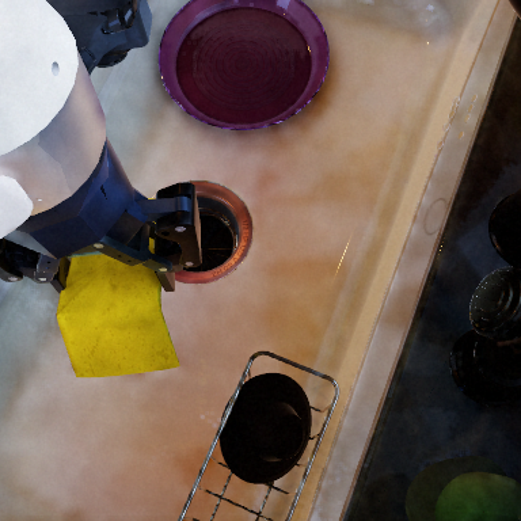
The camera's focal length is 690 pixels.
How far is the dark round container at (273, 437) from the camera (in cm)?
51.4
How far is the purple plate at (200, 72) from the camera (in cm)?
76.0
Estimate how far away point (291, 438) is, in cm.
50.5
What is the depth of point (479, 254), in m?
0.45
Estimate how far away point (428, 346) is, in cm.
43.4
